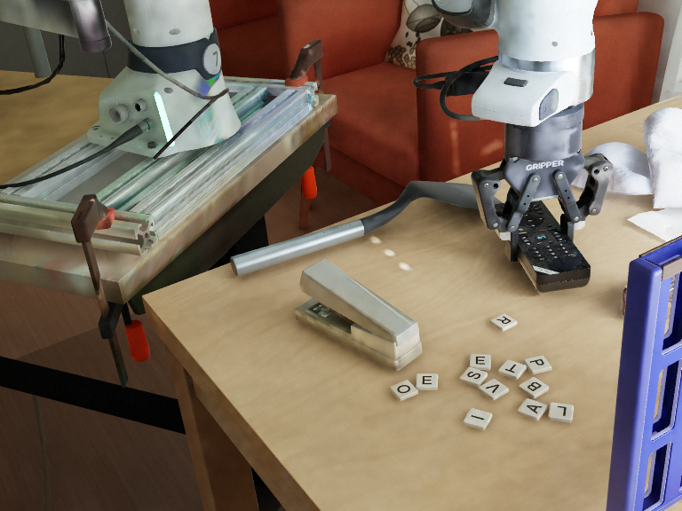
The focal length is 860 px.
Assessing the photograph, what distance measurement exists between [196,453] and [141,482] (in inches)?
30.98

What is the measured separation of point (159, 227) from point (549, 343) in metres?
0.510

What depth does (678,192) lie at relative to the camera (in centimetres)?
96.1

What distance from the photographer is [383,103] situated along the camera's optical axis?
2.166 meters

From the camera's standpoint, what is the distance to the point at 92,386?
1.592 meters

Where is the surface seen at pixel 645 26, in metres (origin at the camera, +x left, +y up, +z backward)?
(-0.716, 0.540, -2.018)

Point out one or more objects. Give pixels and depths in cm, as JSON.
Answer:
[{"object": "spatula", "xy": [468, 197], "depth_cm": 102.1}, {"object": "stapler", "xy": [337, 316], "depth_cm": 83.5}, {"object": "black remote", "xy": [547, 239], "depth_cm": 89.2}]

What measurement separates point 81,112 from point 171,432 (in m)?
0.730

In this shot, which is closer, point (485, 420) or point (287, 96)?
point (485, 420)

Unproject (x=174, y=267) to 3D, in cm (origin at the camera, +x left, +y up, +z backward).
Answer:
(21.4, -1.5, -110.2)

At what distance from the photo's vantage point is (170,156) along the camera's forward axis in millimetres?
1190

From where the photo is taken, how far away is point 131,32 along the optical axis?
3.724 ft

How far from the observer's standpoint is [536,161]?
82.4cm

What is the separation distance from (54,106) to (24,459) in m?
0.771

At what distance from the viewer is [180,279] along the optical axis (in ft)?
3.672

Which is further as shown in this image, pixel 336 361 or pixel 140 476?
pixel 140 476

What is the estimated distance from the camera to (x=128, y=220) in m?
1.048

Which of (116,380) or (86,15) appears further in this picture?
(116,380)
